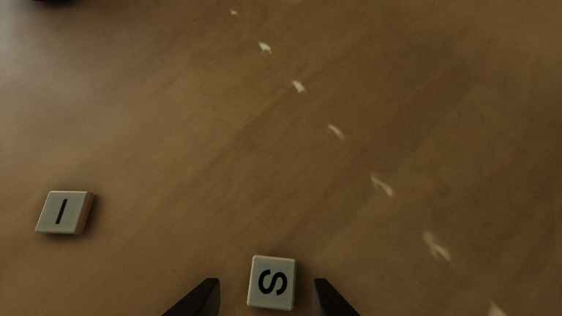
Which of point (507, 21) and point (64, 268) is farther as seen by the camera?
point (507, 21)

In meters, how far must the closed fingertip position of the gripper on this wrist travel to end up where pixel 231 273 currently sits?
0.027

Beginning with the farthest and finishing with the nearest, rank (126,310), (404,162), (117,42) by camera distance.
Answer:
(117,42) → (404,162) → (126,310)

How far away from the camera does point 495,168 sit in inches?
4.31

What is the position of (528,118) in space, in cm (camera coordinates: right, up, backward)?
(13.6, 2.2, -11.9)

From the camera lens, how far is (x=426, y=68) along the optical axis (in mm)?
130

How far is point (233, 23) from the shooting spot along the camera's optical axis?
0.142 m

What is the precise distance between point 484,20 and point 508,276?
0.154 metres

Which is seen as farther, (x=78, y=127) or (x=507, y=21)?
(x=507, y=21)

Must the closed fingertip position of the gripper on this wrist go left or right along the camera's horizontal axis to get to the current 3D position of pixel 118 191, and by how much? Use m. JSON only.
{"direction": "left", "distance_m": 0.074}

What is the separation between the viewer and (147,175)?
10.8cm

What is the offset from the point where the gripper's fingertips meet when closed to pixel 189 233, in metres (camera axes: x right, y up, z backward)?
(-0.036, 0.011, -0.026)

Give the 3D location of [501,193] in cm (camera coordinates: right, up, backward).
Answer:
(10.7, -1.7, -10.5)

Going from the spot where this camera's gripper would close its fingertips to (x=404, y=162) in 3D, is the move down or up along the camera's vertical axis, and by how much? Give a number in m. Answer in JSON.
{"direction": "up", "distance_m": 0.043}

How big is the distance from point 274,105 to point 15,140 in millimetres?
137

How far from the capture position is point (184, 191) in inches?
4.13

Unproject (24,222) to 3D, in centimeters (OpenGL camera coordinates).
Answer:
(-11.8, -3.0, -10.0)

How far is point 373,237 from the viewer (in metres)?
0.098

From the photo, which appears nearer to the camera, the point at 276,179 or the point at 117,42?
the point at 276,179

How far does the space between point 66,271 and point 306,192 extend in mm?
110

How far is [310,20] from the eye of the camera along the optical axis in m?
0.143

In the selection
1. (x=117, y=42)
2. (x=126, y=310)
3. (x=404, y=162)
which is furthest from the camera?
(x=117, y=42)

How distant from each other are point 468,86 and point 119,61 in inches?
8.15

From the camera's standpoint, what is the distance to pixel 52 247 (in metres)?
0.096

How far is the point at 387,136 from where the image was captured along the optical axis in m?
0.115

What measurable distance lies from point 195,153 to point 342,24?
12.3cm

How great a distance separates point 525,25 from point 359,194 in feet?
0.541
